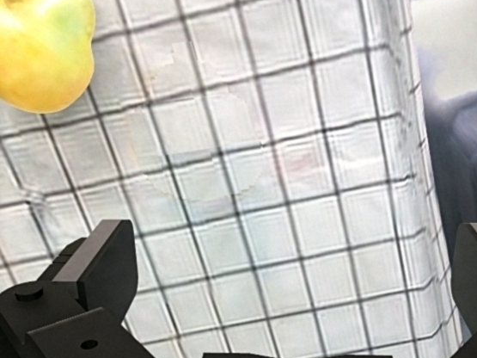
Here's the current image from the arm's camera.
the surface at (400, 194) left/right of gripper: right
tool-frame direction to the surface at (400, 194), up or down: down
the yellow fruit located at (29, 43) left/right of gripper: left
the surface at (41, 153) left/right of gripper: left
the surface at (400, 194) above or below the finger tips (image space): above
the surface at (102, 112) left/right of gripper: left
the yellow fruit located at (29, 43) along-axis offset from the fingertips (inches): 7
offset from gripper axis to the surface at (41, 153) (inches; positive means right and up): [-7, -2]
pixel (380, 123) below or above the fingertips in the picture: above
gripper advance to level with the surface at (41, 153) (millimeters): 253
